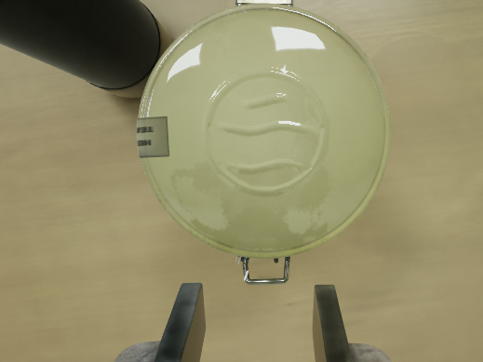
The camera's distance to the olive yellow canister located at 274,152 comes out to 5.5in.
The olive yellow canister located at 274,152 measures 3.6in across.
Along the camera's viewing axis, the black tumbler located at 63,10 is 6.2in out.
